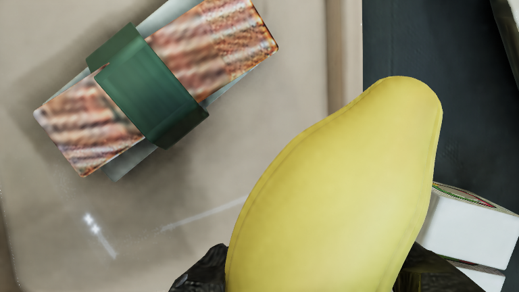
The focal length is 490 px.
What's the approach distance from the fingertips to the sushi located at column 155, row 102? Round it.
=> I'd say 5 cm.
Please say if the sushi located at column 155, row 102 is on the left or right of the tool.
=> left
